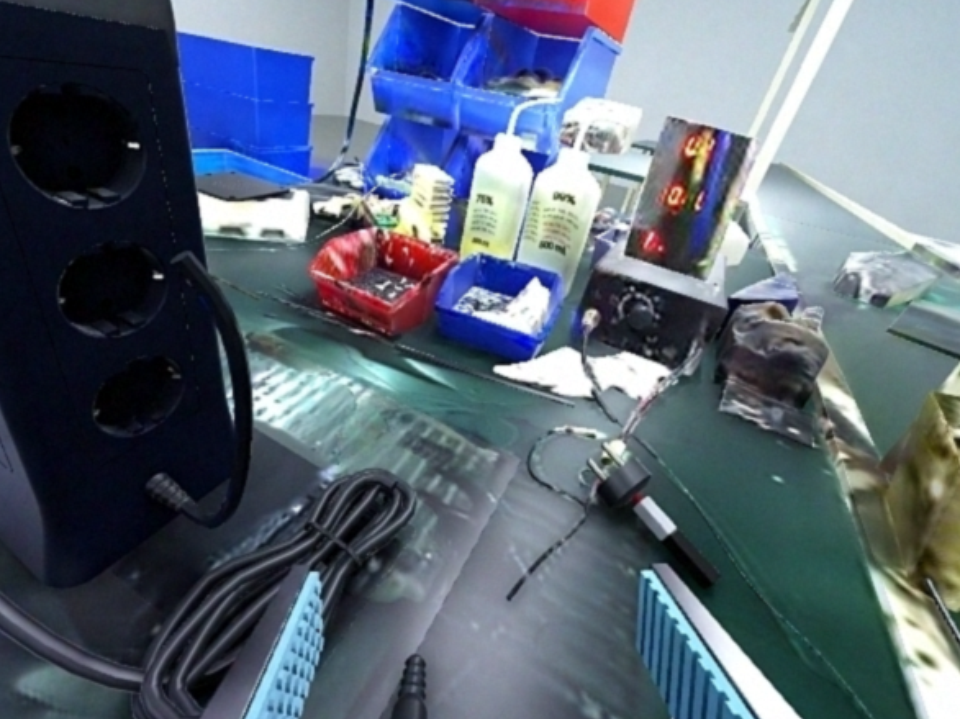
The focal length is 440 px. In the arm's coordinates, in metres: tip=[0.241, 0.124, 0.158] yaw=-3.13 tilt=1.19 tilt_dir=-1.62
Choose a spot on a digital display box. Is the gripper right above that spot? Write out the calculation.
Digital display box: pixel (710, 167)
Where the gripper would land: (432, 705)
Error right in the picture ≈ 0.221 m
Error up in the picture ≈ 0.343 m
Picture right, in the arm's axes = (cos(yaw), sin(yaw)) = (cos(-3.13), sin(-3.13)) = (-1.000, -0.012)
Picture up, in the arm's axes = (-sin(yaw), cos(yaw)) = (0.012, -1.000)
Move = error right · picture right + error up · picture up = 0.221 · (-1.000, -0.012) + 0.343 · (0.012, -1.000) = (-0.217, -0.346) m
Target = tip + move = (0.241, 0.124) + (-0.217, -0.346) = (0.024, -0.222) m
Length of the move = √((-0.217)² + (-0.346)²) = 0.408 m
Lined up (within 0.02 m)? 0.408 ≥ 0.02, so no
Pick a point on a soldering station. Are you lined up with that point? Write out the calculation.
Soldering station: pixel (631, 298)
Where the gripper would land: (432, 705)
Error right in the picture ≈ 0.175 m
Error up in the picture ≈ 0.299 m
Picture right, in the arm's axes = (cos(yaw), sin(yaw)) = (cos(-3.13), sin(-3.13)) = (-1.000, -0.012)
Picture up, in the arm's axes = (-sin(yaw), cos(yaw)) = (0.012, -1.000)
Move = error right · picture right + error up · picture up = 0.175 · (-1.000, -0.012) + 0.299 · (0.012, -1.000) = (-0.171, -0.301) m
Target = tip + move = (0.241, 0.124) + (-0.171, -0.301) = (0.070, -0.177) m
Length of the move = √((-0.171)² + (-0.301)²) = 0.346 m
Lined up (within 0.02 m)? 0.346 ≥ 0.02, so no
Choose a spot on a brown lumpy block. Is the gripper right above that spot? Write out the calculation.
Brown lumpy block: pixel (754, 338)
Where the gripper would land: (432, 705)
Error right in the picture ≈ 0.297 m
Error up in the picture ≈ 0.283 m
Picture right, in the arm's axes = (cos(yaw), sin(yaw)) = (cos(-3.13), sin(-3.13)) = (-1.000, -0.012)
Picture up, in the arm's axes = (-sin(yaw), cos(yaw)) = (0.012, -1.000)
Move = error right · picture right + error up · picture up = 0.297 · (-1.000, -0.012) + 0.283 · (0.012, -1.000) = (-0.294, -0.287) m
Target = tip + move = (0.241, 0.124) + (-0.294, -0.287) = (-0.053, -0.163) m
Length of the move = √((-0.294)² + (-0.287)²) = 0.411 m
Lined up (within 0.02 m)? 0.411 ≥ 0.02, so no
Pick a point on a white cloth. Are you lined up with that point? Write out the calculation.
White cloth: pixel (557, 364)
Where the gripper would land: (432, 705)
Error right in the picture ≈ 0.102 m
Error up in the picture ≈ 0.236 m
Picture right, in the arm's axes = (cos(yaw), sin(yaw)) = (cos(-3.13), sin(-3.13)) = (-1.000, -0.012)
Picture up, in the arm's axes = (-sin(yaw), cos(yaw)) = (0.012, -1.000)
Move = error right · picture right + error up · picture up = 0.102 · (-1.000, -0.012) + 0.236 · (0.012, -1.000) = (-0.099, -0.237) m
Target = tip + move = (0.241, 0.124) + (-0.099, -0.237) = (0.142, -0.113) m
Length of the move = √((-0.099)² + (-0.237)²) = 0.257 m
Lined up (within 0.02 m)? 0.257 ≥ 0.02, so no
